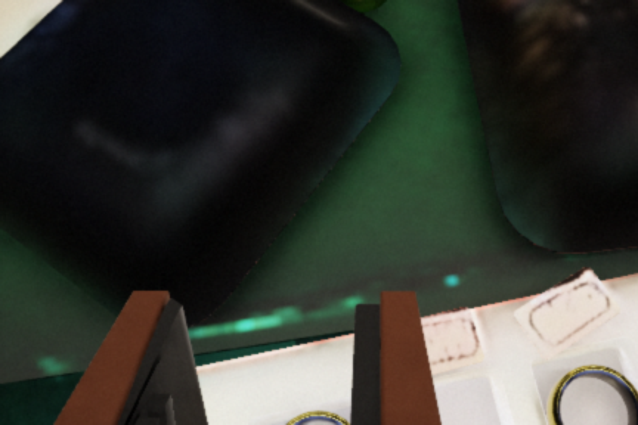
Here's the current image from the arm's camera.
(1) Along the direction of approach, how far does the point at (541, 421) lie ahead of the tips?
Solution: Close to 51mm.
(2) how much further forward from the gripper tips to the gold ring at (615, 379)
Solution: Roughly 62mm.
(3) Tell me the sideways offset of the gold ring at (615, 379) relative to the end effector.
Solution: From here, 73mm right.
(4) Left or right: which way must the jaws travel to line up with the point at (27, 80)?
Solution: The answer is left.
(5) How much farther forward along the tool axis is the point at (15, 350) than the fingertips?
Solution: 80mm more.
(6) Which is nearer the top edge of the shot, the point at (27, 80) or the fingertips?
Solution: The point at (27, 80) is nearer the top of the shot than the fingertips.
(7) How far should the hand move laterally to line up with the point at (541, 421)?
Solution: For the point at (541, 421): 52mm right.
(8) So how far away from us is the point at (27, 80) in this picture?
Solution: Close to 196mm.
